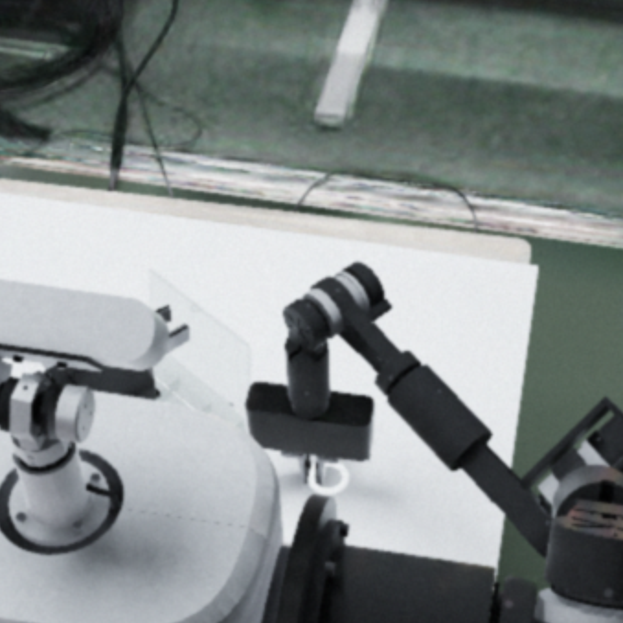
depth of pixel (331, 620)
No need to be exact. -> 1.1 m
Give me the range from the camera to pixel (298, 364). No need to be exact. -> 1.6 m
the camera and pixel (223, 546) less than 0.5 m apart? Answer yes or no. -> No
camera to pixel (35, 294) distance pls
No need to be exact. -> 1.0 m
